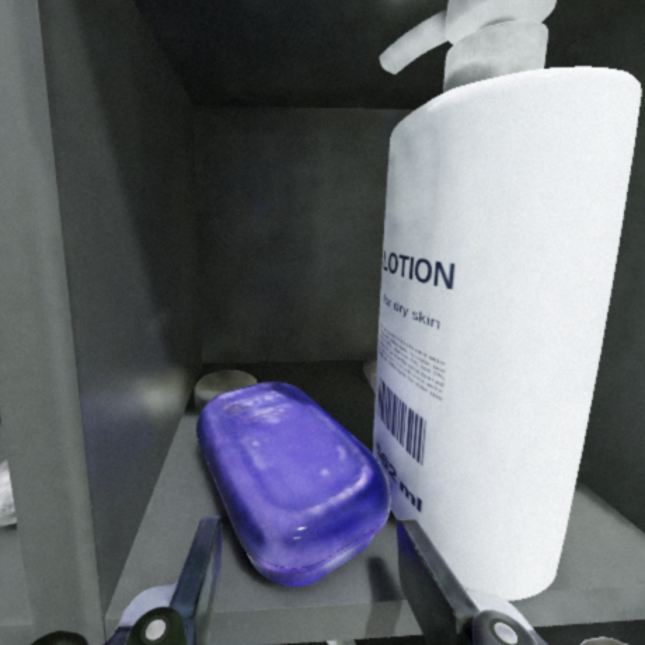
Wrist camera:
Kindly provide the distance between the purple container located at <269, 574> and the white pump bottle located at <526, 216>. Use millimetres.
153
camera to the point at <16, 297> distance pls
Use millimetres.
75
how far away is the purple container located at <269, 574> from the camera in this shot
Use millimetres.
136
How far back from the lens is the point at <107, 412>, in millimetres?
109
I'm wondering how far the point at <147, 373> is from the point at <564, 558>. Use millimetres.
197
